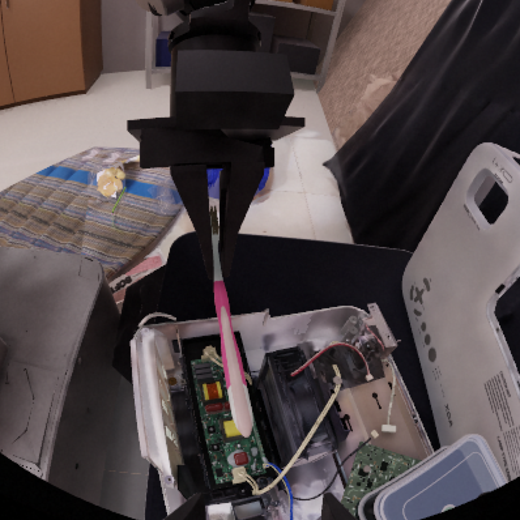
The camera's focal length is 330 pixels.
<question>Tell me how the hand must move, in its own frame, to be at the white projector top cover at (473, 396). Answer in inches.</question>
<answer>7.8 inches to the right; 1.7 inches down; 6.2 inches forward</answer>
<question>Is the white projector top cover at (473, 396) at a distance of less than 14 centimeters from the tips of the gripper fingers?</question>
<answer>no</answer>
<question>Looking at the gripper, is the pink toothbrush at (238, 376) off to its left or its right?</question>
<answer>left</answer>
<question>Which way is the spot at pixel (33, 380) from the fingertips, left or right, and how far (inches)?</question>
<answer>11.4 inches to the left</answer>
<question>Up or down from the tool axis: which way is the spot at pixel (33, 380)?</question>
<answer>down</answer>
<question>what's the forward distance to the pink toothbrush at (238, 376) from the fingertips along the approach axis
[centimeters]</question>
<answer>7.1 centimeters</answer>
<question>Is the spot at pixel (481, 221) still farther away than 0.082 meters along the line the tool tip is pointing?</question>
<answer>yes</answer>
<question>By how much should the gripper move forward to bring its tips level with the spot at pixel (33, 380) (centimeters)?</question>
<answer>19.2 centimeters</answer>
